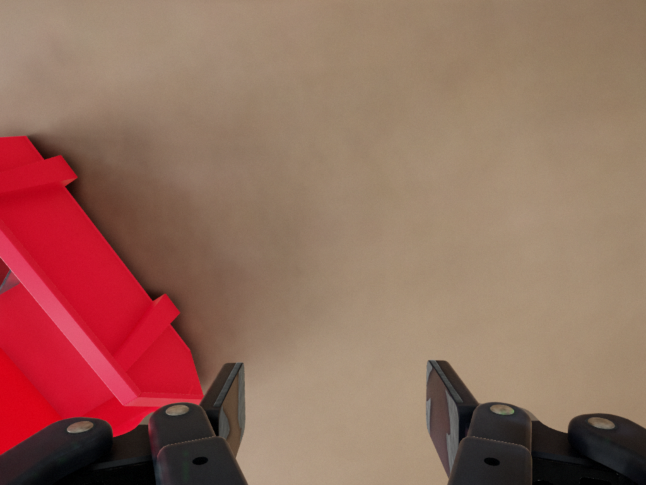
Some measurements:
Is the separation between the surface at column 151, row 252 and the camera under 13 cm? no
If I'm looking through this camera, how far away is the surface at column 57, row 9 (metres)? Somewhere near 0.242 m.
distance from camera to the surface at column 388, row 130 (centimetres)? Close to 25.4 cm.
